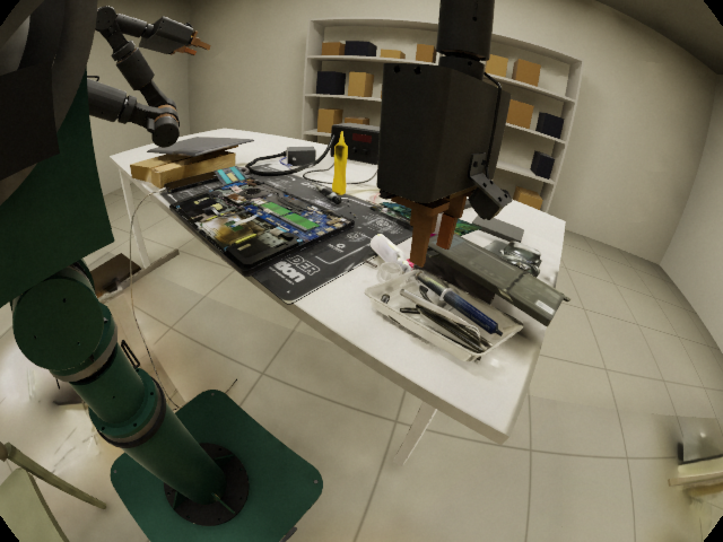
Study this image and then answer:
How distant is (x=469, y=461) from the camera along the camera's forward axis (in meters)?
0.938

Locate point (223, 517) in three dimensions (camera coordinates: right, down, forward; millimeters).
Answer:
(-345, 616, 515)

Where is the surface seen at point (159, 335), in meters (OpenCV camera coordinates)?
(-1.035, 0.334, 1.280)

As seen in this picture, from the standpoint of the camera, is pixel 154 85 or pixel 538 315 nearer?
pixel 538 315

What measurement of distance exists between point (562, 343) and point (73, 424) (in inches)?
101.40

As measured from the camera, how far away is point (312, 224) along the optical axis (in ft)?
1.702

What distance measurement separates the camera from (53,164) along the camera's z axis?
0.340 feet

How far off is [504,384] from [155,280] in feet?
6.581

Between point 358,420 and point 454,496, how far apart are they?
47.7 cm

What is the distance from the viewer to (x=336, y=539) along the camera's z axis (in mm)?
681

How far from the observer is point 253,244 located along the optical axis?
1.508 ft

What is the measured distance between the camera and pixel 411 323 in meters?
0.339

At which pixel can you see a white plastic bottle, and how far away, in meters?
(399, 258), 0.439 meters

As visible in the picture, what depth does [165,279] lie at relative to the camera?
165.2 cm

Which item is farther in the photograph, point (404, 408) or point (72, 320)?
point (404, 408)

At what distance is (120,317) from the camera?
51.95 inches

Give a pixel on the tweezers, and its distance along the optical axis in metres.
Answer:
[423,303], 0.365 metres

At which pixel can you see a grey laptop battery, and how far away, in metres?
(540,305), 0.315 metres

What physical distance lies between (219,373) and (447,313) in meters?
1.172
